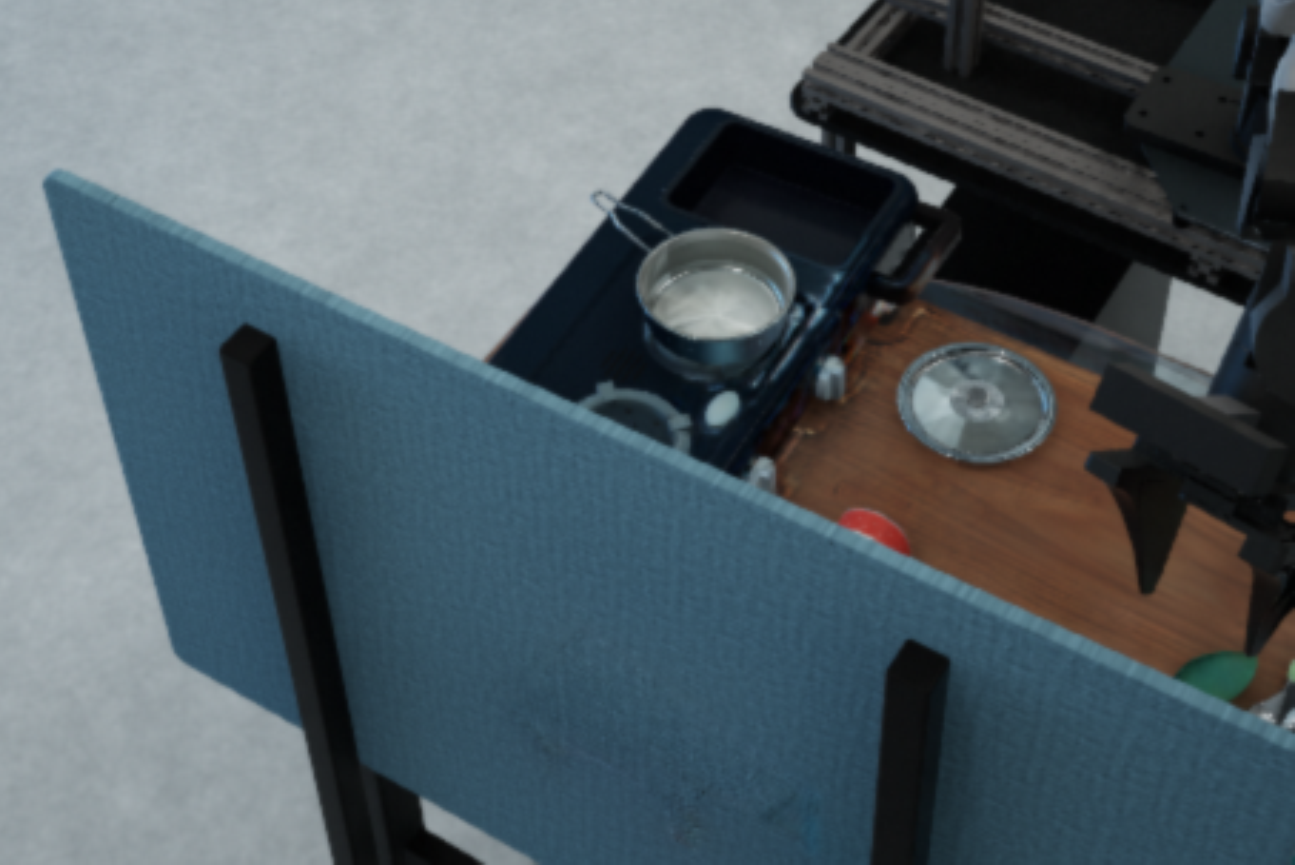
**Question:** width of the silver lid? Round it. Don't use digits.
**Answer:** Ten centimetres.

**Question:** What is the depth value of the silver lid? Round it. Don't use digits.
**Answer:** One hundred forty-four centimetres.

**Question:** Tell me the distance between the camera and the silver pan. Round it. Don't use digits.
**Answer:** One hundred forty-five centimetres.

